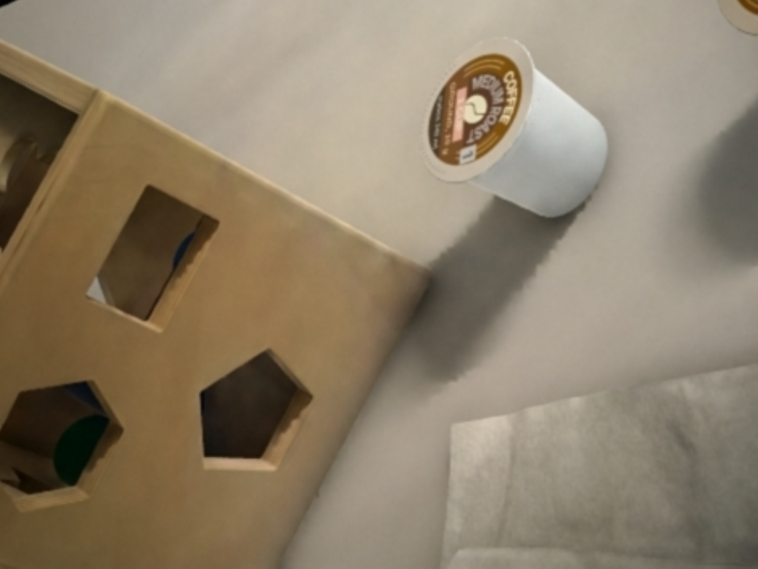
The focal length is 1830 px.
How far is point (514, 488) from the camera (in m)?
0.557
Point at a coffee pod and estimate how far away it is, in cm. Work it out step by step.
Position in the image: (496, 149)
Opposite edges: (442, 74), (574, 207)
Apparent span = √((574 − 442)² + (207 − 74)²) = 187 px
True span ≈ 6.0 cm
Depth = focal length × true span ÷ apparent span = 1830 × 6.0 ÷ 187 = 58.7 cm
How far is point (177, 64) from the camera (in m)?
0.782
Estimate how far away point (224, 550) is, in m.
0.597
